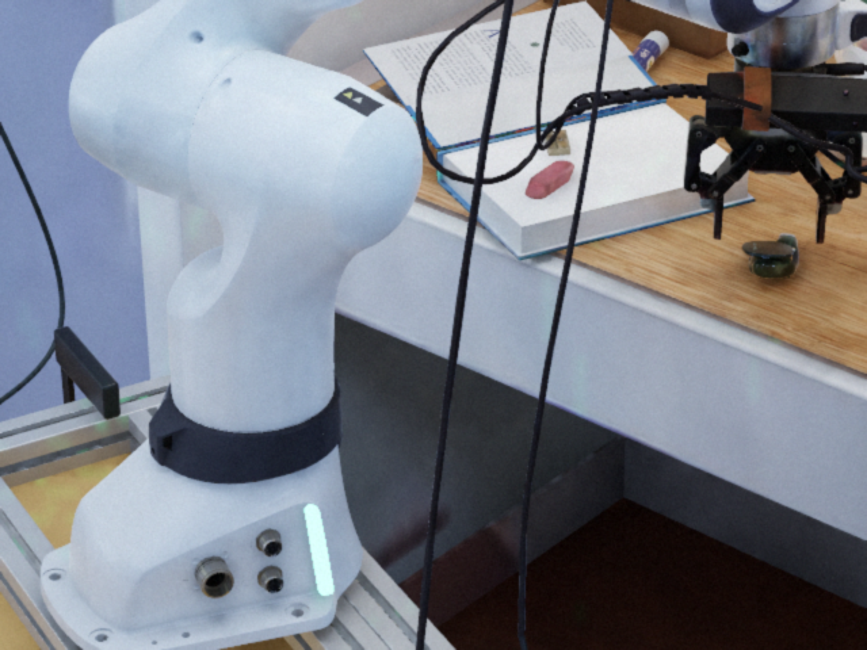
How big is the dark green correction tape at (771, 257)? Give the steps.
Physical span: about 4.5 cm
Edge pixels: (747, 264), (799, 252)
Span in pixels = sqrt((799 - 747)^2 + (264 - 252)^2) = 53 px
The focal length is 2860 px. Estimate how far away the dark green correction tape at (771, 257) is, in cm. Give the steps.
Distance = focal length * physical span / span in pixels = 2860 * 4.5 / 53 = 242.8 cm
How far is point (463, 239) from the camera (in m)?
2.50
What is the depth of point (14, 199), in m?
2.77
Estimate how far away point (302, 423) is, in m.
1.90
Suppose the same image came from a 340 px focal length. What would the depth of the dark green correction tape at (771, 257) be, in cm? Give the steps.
Distance = focal length * physical span / span in pixels = 340 * 4.5 / 53 = 28.9 cm
